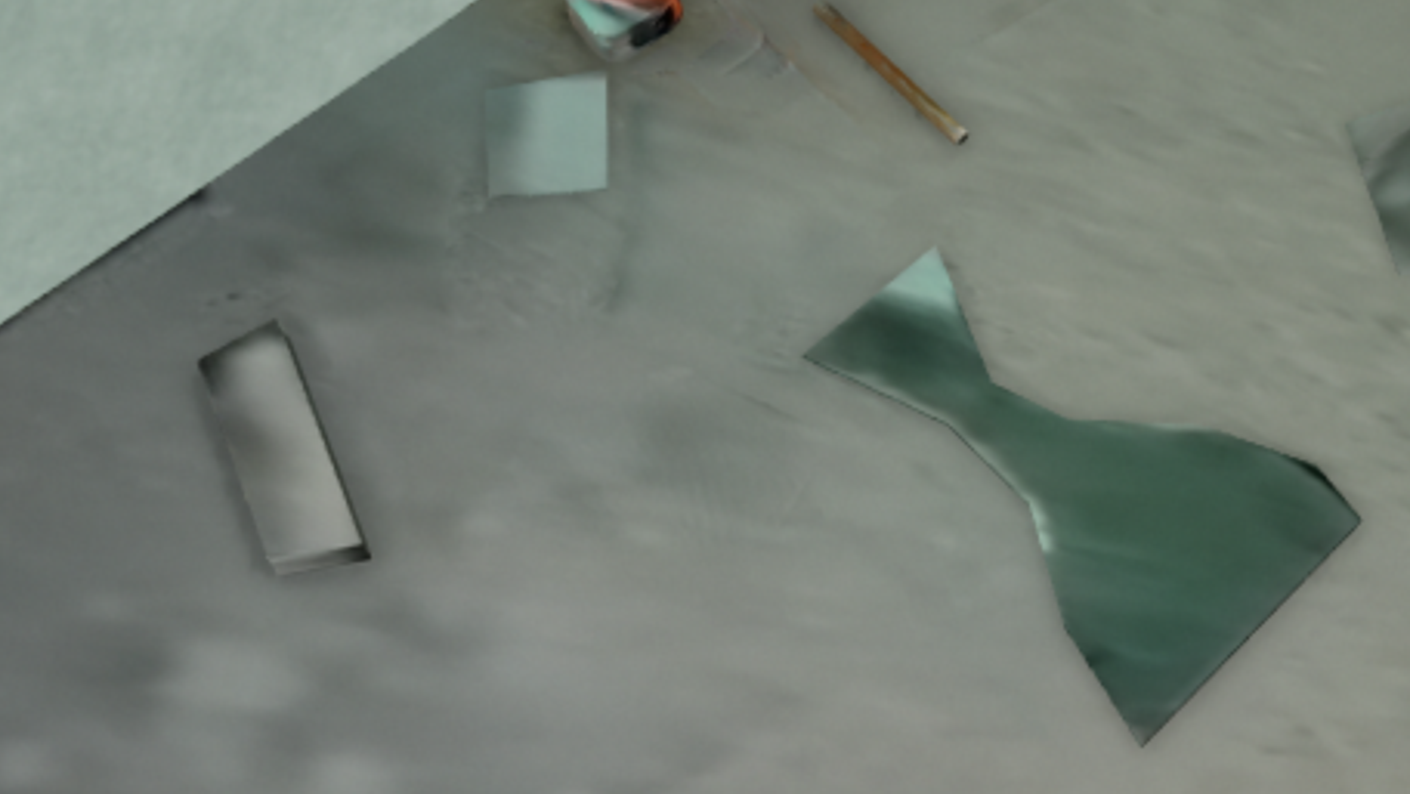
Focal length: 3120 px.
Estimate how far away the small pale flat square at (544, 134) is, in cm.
209.7
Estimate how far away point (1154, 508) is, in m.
1.844
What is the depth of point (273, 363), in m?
1.992
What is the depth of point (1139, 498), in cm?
184.8
